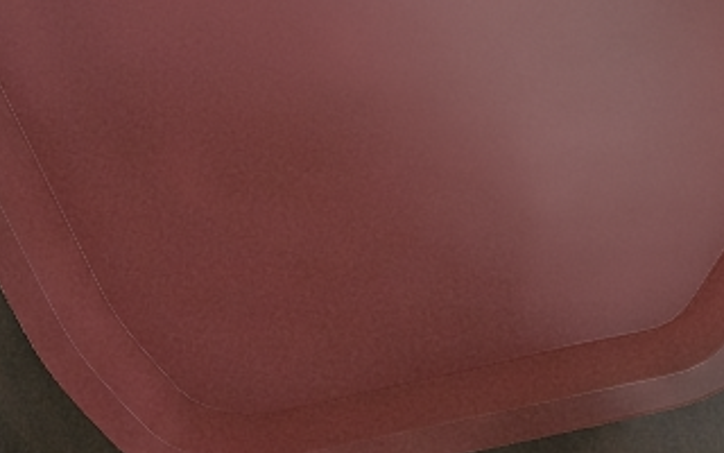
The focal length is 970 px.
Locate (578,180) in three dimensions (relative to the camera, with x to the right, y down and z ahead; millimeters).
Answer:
(33, -7, 146)

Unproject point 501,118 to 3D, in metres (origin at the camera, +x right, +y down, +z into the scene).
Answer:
(0.021, -0.016, 0.144)

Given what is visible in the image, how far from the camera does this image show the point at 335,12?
5.60 inches

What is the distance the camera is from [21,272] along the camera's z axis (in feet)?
0.47

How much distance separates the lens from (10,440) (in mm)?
157

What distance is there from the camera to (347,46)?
5.63 inches

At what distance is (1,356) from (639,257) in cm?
10.2

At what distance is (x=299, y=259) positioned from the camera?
148 millimetres

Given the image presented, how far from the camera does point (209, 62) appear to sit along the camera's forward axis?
14.4 centimetres

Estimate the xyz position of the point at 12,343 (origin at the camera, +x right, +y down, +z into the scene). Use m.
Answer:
(-0.056, 0.019, 0.154)

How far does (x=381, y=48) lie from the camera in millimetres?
143

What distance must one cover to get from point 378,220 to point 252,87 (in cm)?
2.7

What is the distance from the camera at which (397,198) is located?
147 millimetres

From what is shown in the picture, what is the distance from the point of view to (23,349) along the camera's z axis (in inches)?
6.06

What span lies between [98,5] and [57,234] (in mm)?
34
